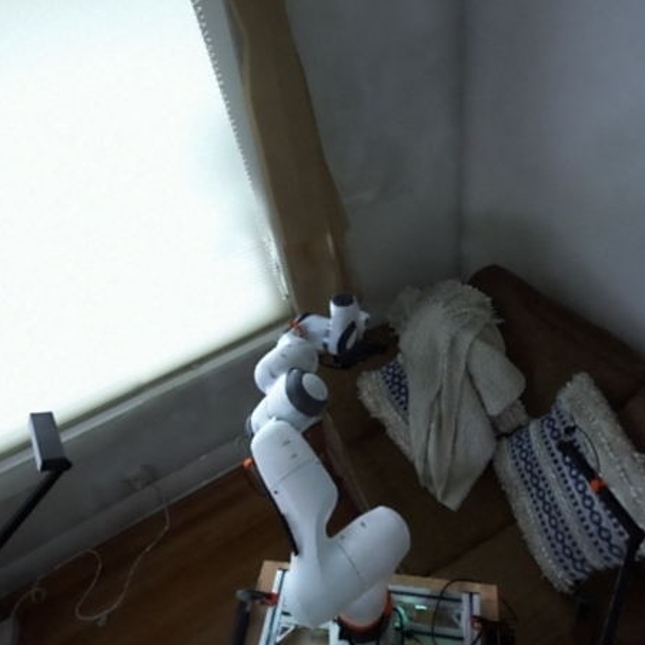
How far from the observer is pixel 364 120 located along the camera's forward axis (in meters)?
1.647

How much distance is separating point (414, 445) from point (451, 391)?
0.751 feet

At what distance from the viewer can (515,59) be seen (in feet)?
4.810

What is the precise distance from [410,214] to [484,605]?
1.428 metres

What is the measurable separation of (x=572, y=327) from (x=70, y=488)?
2.003m

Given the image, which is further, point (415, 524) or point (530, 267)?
point (530, 267)

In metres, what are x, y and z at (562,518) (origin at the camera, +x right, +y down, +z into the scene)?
(0.698, 0.560, 1.322)

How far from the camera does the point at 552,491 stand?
136.1cm

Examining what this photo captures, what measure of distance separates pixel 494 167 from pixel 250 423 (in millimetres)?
1381

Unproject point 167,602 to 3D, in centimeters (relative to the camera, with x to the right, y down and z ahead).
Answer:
(-60.3, 112.4, 200.0)

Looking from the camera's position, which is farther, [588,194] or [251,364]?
[251,364]

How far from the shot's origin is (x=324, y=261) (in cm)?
156.0

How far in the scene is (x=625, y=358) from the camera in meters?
1.394

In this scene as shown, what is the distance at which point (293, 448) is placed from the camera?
3.041 ft

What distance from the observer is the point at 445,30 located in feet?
5.206

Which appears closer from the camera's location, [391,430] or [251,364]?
[391,430]

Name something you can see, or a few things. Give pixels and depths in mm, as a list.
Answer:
- curtain (293, 164): 1323 mm
- pillow (393, 408): 1641 mm

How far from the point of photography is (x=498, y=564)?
1.419 m
